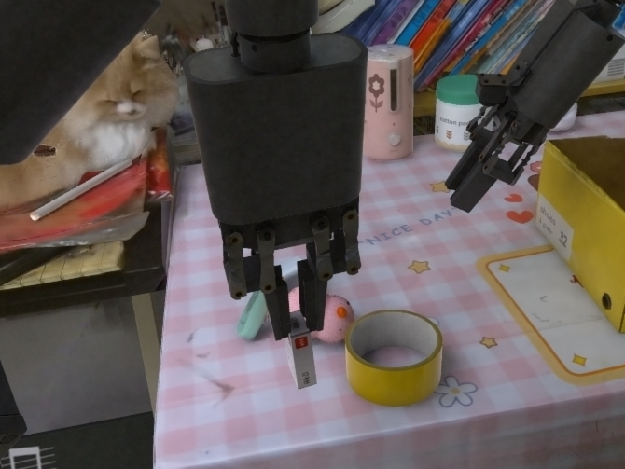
Please identify which of the shelf book at 446,1 and the thin white stick at 44,208 is nearest the camera.
A. the shelf book
B. the thin white stick
Answer:
B
I need to know if the spot at 129,112 is closer than 49 inches to the camera.
A. No
B. Yes
Answer:
B
what depth is the small white staple box at 300,341 at
A. 10.1 inches
B. 17.9 inches
Answer:
B
I wonder if the spot at 492,4 is further away from the camera than the yellow tape roll at 367,379.
A. No
B. Yes
Answer:
B
Is the spot at 610,310 out past 20 inches from the camera?
A. Yes
B. No
Answer:
A
When you look at this picture and think about how far things are from the camera, which would you say is nearer, the spot at 206,78 or the spot at 483,158?
A. the spot at 206,78
B. the spot at 483,158
Answer:
A
Next: the spot at 187,100 or the spot at 111,105, which is closer to the camera?
A. the spot at 111,105
B. the spot at 187,100
Answer:
A
